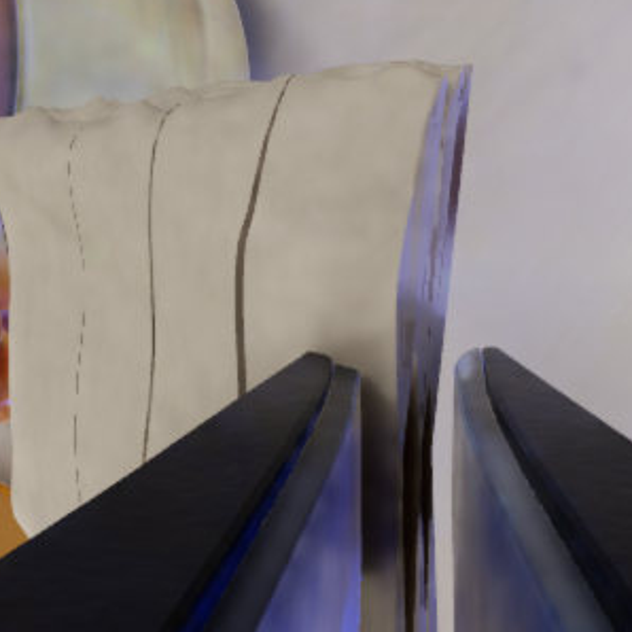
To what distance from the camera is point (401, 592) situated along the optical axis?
0.305ft

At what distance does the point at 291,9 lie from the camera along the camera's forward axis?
9.70 inches

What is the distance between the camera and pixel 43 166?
12.8 cm

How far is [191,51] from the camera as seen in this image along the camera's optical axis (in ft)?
0.749

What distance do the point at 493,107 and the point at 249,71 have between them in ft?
0.171

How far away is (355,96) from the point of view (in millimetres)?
95

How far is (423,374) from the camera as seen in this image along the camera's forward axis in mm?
92

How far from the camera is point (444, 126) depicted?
91 mm

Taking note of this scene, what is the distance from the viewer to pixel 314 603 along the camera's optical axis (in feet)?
0.233

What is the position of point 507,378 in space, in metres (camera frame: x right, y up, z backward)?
(0.013, -0.004, -0.087)

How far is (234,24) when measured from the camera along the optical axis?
245 mm

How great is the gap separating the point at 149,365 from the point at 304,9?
5.70 inches

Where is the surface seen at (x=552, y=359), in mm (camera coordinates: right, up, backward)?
(40, -7, -224)

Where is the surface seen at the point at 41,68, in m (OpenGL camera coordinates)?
(-0.039, 0.035, -0.189)

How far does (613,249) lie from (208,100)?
12.3cm
